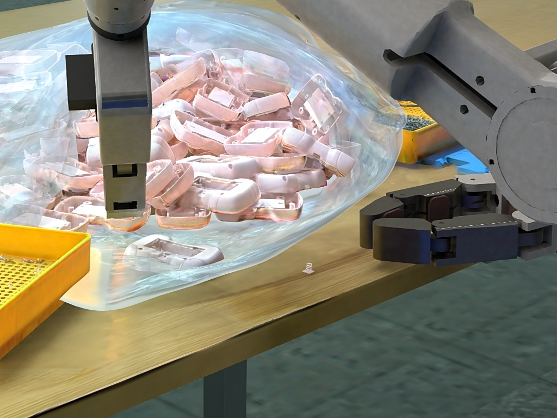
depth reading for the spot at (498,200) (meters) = 1.4
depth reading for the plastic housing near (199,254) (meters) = 1.3
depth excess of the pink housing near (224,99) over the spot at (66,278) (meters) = 0.4
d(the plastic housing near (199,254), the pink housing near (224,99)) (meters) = 0.4
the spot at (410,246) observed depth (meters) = 1.3
